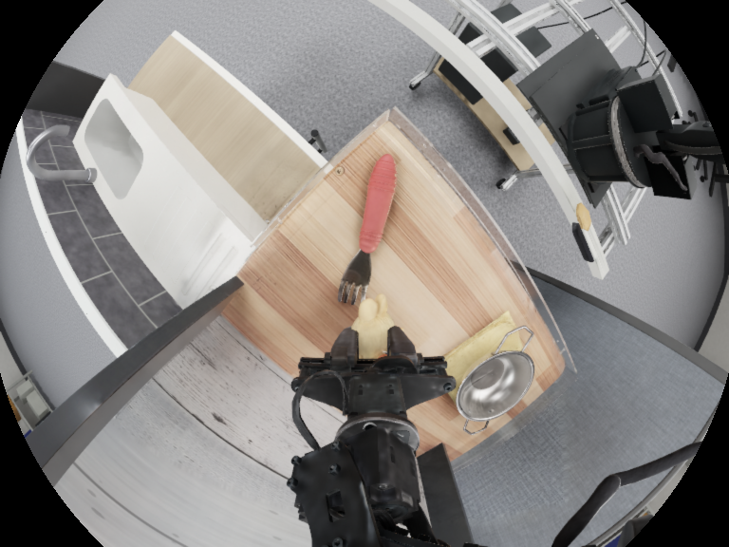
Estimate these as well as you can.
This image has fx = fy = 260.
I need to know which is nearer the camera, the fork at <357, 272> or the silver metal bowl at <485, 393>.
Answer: the fork
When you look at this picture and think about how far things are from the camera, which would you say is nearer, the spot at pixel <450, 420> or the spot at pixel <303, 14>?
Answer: the spot at pixel <450, 420>
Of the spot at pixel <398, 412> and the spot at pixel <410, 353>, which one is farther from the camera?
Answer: the spot at pixel <410, 353>
